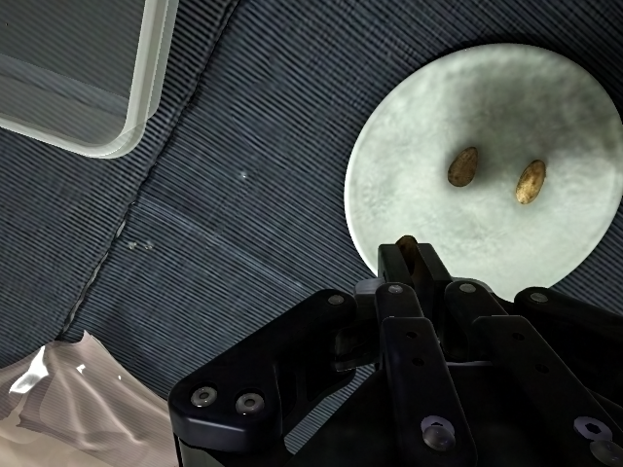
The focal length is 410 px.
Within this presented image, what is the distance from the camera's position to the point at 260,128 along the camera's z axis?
21.5 centimetres

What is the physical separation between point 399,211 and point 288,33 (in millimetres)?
105

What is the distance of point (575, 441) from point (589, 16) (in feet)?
0.656

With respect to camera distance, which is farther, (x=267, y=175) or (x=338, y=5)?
(x=267, y=175)

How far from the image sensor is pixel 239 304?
0.257 metres

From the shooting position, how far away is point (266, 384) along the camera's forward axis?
0.086m

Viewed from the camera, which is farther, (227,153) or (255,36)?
(227,153)

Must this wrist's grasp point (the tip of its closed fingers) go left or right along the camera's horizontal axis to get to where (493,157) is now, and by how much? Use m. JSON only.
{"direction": "right", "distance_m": 0.055}

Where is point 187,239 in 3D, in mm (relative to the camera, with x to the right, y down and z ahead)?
(-72, 4, 242)

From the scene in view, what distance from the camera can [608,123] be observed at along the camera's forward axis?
7.71 inches

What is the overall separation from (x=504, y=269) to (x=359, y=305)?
0.465 feet

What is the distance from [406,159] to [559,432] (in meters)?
0.161

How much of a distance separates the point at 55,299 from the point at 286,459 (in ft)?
0.789

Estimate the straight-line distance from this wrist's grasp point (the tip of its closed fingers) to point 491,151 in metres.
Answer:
0.087

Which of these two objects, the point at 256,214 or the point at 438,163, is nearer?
the point at 438,163

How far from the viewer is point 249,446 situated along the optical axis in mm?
79

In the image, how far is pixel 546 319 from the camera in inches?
4.36

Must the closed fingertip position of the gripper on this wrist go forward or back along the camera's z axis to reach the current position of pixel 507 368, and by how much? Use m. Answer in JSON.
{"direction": "back", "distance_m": 0.084}

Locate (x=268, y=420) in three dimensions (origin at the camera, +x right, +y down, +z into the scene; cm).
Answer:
(-0.8, 3.6, 7.9)

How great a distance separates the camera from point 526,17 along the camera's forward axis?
0.626 feet

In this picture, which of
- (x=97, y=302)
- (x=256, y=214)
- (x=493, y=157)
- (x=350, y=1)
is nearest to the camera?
(x=350, y=1)

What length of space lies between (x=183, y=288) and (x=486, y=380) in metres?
0.203

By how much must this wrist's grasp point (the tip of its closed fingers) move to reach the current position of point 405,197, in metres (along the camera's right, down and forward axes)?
(0.013, -0.032, 0.052)

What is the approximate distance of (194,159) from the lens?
22.3cm

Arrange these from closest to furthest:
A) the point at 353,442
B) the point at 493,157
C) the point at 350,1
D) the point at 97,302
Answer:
the point at 353,442 < the point at 350,1 < the point at 493,157 < the point at 97,302

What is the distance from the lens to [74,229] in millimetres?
242

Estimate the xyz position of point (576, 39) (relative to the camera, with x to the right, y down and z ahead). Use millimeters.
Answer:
(124, -91, 193)
